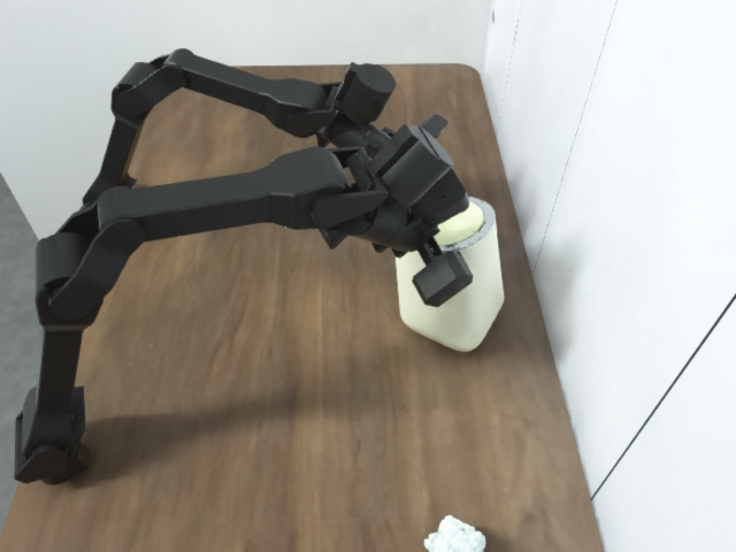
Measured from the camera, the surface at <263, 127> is fifty-one inches away.
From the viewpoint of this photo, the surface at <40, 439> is twenty-eight inches away.
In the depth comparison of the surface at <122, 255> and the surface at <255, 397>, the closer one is the surface at <122, 255>.
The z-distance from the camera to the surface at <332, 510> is thirty-one inches.
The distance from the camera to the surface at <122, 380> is thirty-six inches.
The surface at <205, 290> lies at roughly forty inches from the camera.
